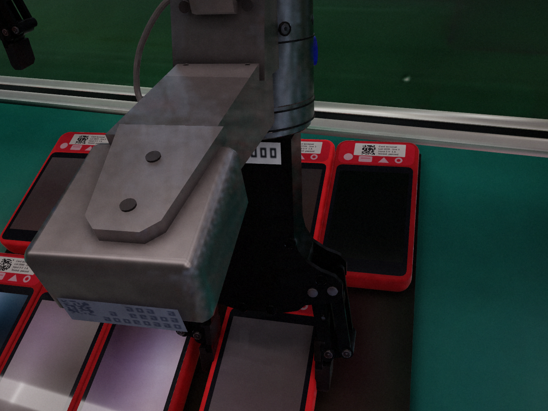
Operator: Compute the norm of the vector from the terminal at pixel x=368, y=172 to the spot at pixel x=284, y=335. [mm]
Robot: ~140 mm.
Operator: Compute the norm of the vector from the spot at pixel x=59, y=255 to the spot at pixel x=342, y=209. [mm]
Robot: ~260 mm.
Operator: How far off is the terminal at pixel x=368, y=172 from whoever took this picture, in mm?
Robot: ~382 mm.
Operator: How much is the distance from the spot at pixel x=507, y=315 to the spot at pixel x=196, y=56, in mm?
Robot: ~255 mm.
Operator: Quick check: how far is the spot at pixel x=186, y=342 from the spot at pixel x=137, y=33, in mm?
Robot: ~403 mm.
Operator: Checking: how far is the spot at pixel x=507, y=315 from my camera right now, in mm?
Robot: ~330 mm.
Operator: What's the camera depth reading for the spot at pixel x=137, y=33, in mm?
Robot: ~594 mm.
